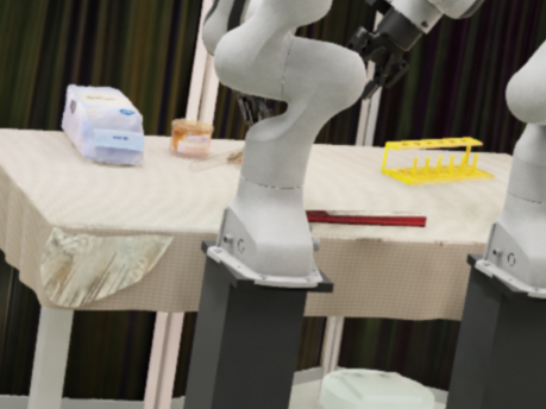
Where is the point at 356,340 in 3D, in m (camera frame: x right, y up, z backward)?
(0.192, -0.313, -5.656)

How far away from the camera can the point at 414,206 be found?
15.398 feet

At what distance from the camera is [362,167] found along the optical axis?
4.921 meters

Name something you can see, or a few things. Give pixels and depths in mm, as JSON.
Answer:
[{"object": "light blue tissue pack", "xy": [117, 142], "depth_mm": 4626}, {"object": "yellow test tube rack", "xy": [440, 171], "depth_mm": 4951}, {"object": "clear jar", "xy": [196, 149], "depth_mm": 4770}]

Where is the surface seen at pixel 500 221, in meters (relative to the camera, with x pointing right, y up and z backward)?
(0.398, -0.030, -4.310)

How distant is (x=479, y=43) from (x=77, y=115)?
112.4 centimetres

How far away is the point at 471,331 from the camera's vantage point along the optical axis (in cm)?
438.9

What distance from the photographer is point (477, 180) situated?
16.245 ft

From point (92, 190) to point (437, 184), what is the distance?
77.6 centimetres

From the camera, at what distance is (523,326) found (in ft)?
14.154

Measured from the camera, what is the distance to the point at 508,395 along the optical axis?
4347mm

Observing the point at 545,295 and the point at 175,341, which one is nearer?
the point at 545,295

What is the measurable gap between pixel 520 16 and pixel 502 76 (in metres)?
0.142

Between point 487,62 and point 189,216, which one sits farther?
point 487,62

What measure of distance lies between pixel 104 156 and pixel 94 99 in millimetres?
157

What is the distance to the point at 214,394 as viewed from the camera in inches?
163.94

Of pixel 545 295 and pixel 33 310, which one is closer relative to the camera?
pixel 545 295

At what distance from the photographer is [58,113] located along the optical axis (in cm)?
506.0
